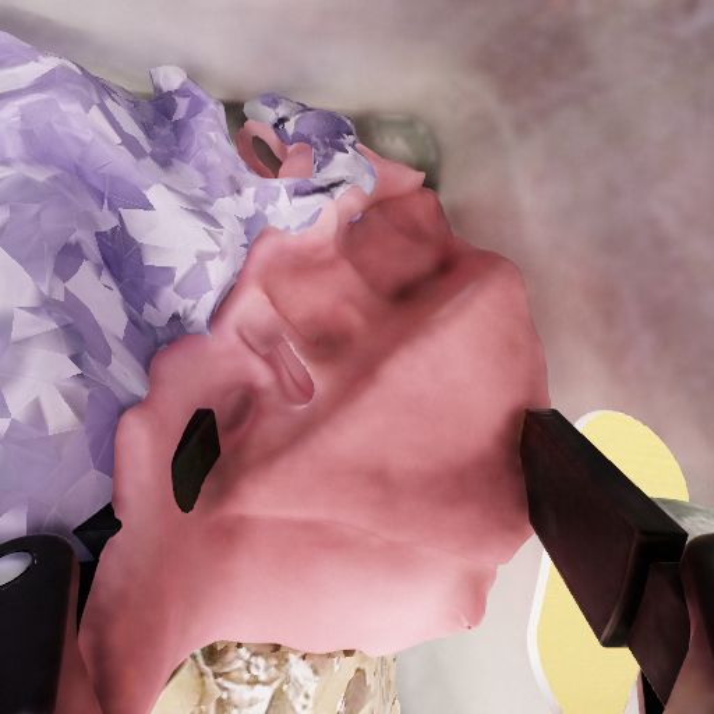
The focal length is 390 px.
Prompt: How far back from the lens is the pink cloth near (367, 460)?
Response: 7.9 cm

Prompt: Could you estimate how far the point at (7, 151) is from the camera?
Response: 6.9 cm

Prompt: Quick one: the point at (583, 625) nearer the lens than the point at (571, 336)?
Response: no

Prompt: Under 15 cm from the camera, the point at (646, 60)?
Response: yes

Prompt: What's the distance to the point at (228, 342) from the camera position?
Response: 9.1 cm

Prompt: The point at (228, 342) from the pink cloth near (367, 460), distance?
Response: 4.2 cm

